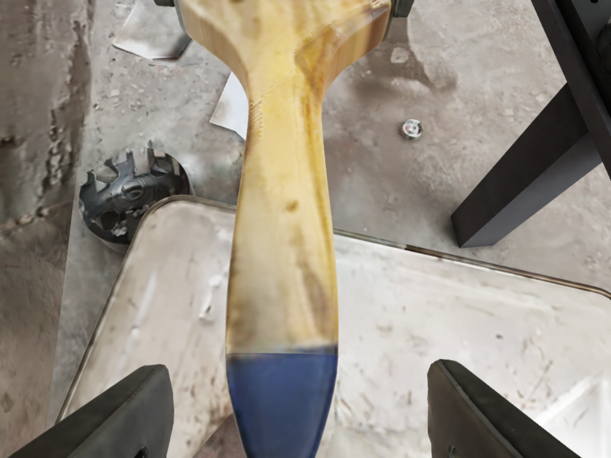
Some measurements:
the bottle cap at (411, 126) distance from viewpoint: 21.2 inches
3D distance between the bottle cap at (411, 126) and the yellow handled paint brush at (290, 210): 19.3 inches
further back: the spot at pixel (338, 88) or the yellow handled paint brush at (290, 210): the spot at pixel (338, 88)
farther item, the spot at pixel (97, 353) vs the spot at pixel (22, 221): the spot at pixel (22, 221)
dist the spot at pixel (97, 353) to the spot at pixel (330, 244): 5.6 inches
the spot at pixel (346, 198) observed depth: 19.8 inches
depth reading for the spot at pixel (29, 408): 14.7 inches
